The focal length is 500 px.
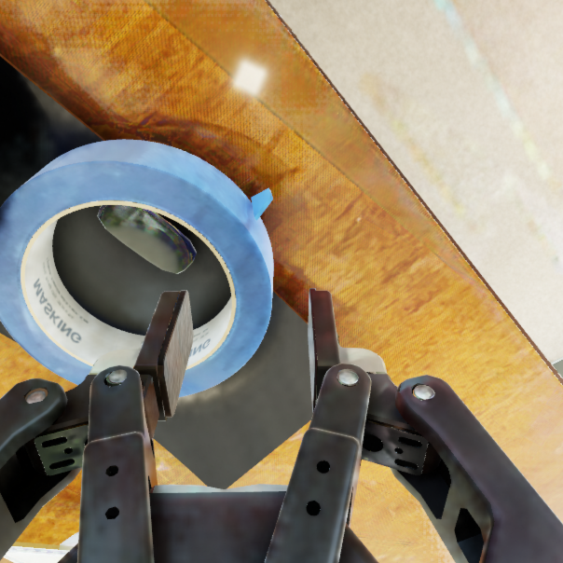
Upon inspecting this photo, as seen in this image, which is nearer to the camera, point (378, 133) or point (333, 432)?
point (333, 432)

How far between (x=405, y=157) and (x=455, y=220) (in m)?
0.194

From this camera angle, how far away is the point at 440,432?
111 millimetres

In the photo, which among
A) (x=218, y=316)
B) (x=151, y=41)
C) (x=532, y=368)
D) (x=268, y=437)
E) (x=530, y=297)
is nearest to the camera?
(x=151, y=41)

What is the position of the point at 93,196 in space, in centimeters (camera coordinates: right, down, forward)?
(-6.4, -2.9, 17.0)

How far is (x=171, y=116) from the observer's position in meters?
0.199

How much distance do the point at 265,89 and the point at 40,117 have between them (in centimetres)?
8.4

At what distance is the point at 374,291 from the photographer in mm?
251

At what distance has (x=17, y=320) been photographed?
199mm

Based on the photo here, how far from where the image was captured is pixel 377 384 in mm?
131

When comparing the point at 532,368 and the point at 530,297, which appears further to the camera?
the point at 530,297

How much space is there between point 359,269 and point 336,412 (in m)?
0.135

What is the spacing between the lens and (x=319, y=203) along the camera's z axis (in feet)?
0.737

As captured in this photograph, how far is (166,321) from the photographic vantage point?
15.0 cm

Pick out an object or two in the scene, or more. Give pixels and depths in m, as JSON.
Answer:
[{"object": "blue tape roll", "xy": [46, 334], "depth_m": 0.202}]

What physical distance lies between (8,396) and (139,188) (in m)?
0.077

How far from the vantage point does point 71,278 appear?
0.717ft

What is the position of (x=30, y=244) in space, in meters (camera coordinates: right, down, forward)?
(-0.090, -0.013, 0.180)
